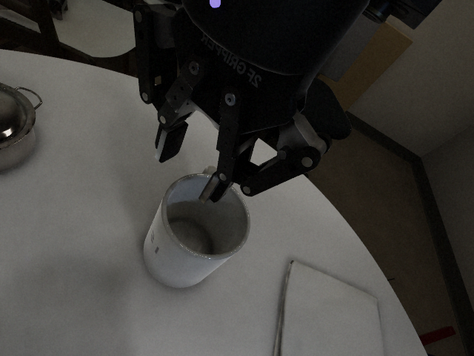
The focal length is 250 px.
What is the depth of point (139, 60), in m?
0.16
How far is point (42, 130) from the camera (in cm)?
30.1
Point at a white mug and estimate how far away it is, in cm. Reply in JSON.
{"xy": [185, 254], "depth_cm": 19.7}
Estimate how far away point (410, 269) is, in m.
1.59
